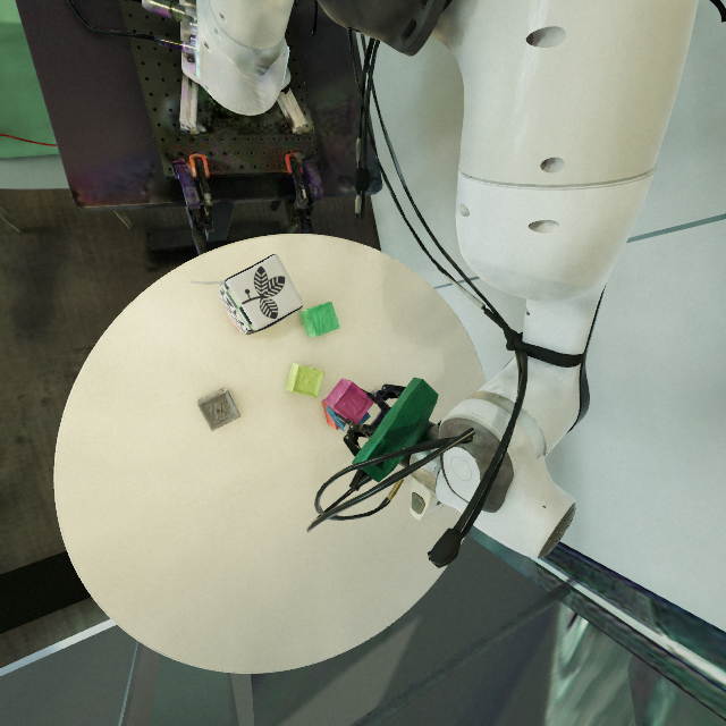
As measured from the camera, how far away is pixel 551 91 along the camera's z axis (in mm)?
170

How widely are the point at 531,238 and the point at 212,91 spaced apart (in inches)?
27.11

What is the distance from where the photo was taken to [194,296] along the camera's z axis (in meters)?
0.669

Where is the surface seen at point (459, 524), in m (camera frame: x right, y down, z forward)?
(0.070, 0.117, 0.267)

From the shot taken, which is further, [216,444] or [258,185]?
[258,185]

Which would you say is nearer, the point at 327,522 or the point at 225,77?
the point at 225,77

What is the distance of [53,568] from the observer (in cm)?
147.0

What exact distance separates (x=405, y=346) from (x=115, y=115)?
27.29 inches

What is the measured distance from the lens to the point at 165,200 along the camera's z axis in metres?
0.678

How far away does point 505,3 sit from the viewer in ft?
0.559

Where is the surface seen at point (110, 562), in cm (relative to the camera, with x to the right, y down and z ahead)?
(-43.8, 34.5, 63.7)

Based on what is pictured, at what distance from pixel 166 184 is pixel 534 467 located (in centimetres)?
75.4

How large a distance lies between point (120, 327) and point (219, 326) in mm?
157

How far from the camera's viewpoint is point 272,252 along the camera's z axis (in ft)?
2.364

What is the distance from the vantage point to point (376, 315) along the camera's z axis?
81.6 centimetres

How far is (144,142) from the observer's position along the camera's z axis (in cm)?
66.1

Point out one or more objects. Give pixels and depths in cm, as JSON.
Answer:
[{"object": "patterned cube", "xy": [247, 288], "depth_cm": 47.9}, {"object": "green cube", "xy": [321, 324], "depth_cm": 71.2}, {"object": "magenta cube", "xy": [351, 395], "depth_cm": 61.0}, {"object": "yellow-green cube", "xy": [296, 385], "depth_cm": 69.9}, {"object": "grey cube", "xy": [213, 406], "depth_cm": 64.3}]

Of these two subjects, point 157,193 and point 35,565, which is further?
point 35,565
